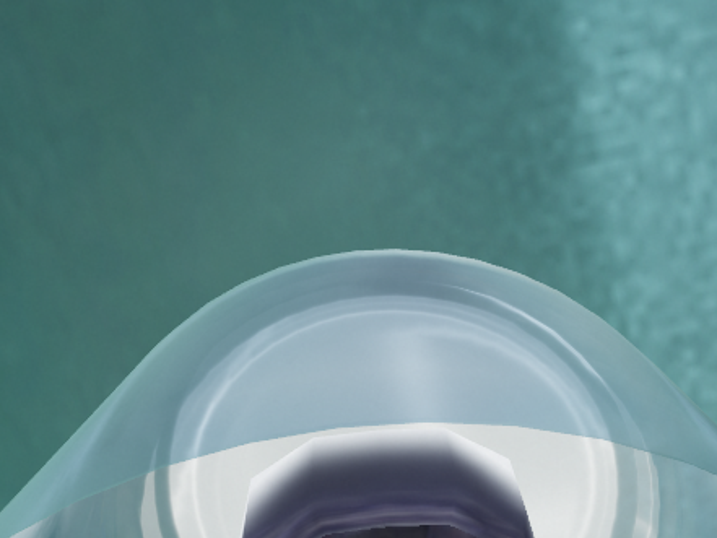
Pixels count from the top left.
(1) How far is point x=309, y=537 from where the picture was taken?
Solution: Roughly 89 mm from the viewpoint.
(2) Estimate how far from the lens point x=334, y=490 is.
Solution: The camera is 89 mm from point x=334, y=490.
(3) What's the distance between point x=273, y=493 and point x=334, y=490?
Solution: Looks like 7 mm.
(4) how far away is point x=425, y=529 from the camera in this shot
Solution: Maybe 99 mm.
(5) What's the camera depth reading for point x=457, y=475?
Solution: Maybe 90 mm.
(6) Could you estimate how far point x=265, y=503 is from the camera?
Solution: Close to 93 mm.
